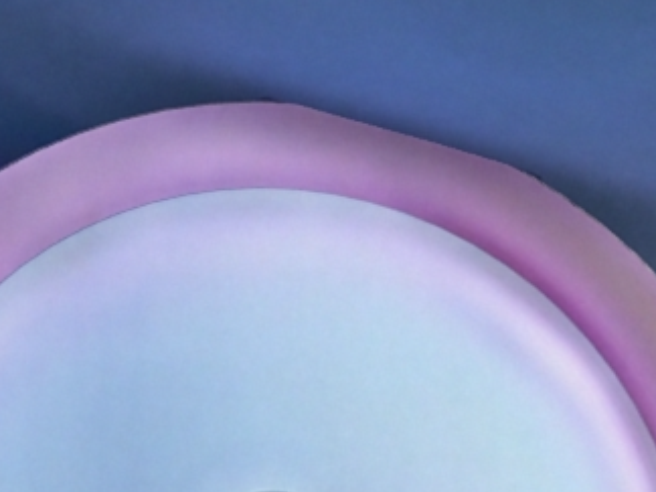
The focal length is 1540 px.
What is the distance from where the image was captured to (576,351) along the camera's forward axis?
0.388ft

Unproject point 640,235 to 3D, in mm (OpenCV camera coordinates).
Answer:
(25, -1, 131)

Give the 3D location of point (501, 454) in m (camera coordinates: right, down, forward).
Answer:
(0.012, 0.015, 0.114)

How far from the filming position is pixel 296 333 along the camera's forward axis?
0.382 feet

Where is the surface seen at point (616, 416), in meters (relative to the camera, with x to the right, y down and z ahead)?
(0.021, 0.013, 0.116)

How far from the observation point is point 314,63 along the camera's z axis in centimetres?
11.8

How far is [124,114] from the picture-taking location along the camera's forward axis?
136mm

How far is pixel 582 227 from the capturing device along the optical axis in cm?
12.4

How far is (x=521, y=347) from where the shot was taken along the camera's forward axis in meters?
0.118

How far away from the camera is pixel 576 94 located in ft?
0.366

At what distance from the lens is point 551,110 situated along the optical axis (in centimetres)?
11.5

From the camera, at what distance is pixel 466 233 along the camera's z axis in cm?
12.2
